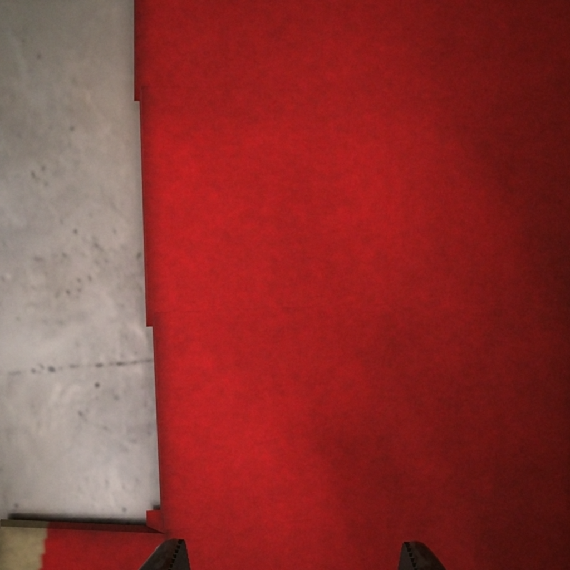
Estimate depth: the spot at pixel column 150, row 456. Answer in cm.

16.4 centimetres

Tell me the distance between the camera and the spot at pixel column 172, row 505. Answer in cm.

16.0 centimetres

I want to know how far the spot at pixel column 175, row 146 is from the camera. Answer in cm.

15.7 centimetres

distance the spot at pixel column 172, row 505 and the spot at pixel column 536, row 0
Answer in cm.

20.1 centimetres

Any idea how far the spot at pixel column 150, row 456 is from the spot at pixel column 266, row 326 in cm?

5.7 centimetres

How far away does the spot at pixel column 18, row 424 sit from the point where this was shot in cm?

16.1 centimetres

